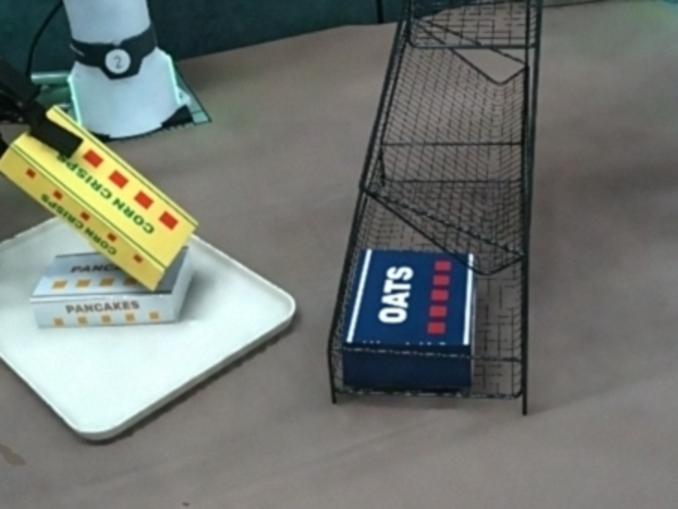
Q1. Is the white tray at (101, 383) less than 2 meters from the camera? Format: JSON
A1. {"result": true}

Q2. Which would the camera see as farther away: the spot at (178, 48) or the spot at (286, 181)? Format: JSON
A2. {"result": "spot at (178, 48)"}

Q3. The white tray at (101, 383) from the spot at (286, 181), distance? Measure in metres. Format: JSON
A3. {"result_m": 0.4}

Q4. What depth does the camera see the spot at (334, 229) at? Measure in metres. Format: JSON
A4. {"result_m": 1.2}

